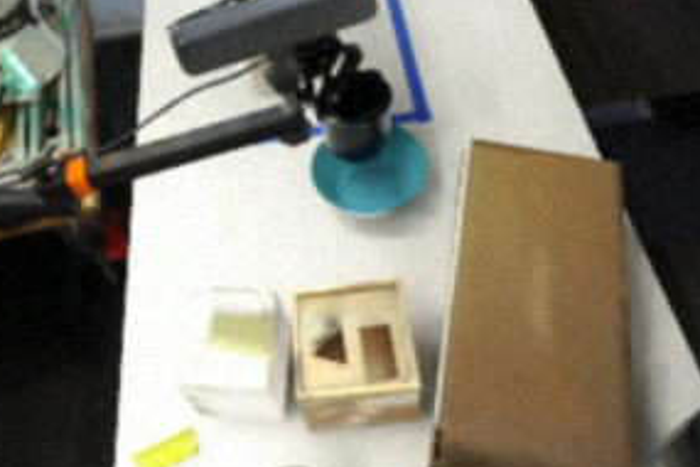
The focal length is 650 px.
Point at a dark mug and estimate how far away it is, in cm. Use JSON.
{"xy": [352, 124], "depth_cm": 88.2}
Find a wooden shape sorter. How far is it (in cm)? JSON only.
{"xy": [384, 401], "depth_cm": 75.9}
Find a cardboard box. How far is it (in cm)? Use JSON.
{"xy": [531, 298], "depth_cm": 76.4}
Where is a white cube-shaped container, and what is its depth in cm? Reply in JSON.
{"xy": [246, 374], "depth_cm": 77.0}
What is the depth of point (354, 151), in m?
0.932
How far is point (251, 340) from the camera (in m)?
0.793
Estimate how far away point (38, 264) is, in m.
1.753
